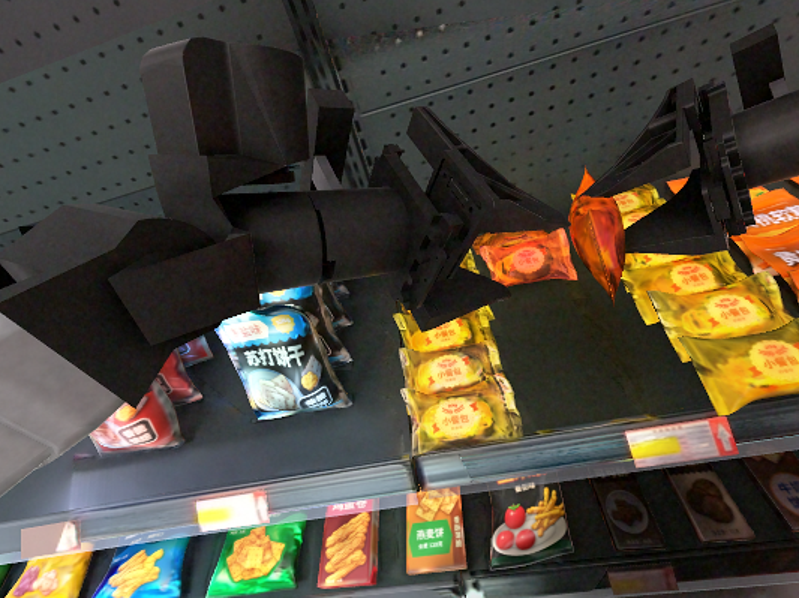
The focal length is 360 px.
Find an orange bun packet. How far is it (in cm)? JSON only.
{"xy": [603, 233], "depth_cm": 26.6}
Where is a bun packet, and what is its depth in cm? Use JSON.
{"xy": [468, 418], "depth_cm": 37.8}
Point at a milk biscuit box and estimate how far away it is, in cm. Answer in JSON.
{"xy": [781, 469], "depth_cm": 54.9}
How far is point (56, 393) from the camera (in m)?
0.117
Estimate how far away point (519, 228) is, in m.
0.213
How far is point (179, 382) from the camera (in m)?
0.528
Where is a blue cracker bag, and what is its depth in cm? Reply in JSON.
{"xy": [276, 378], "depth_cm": 42.2}
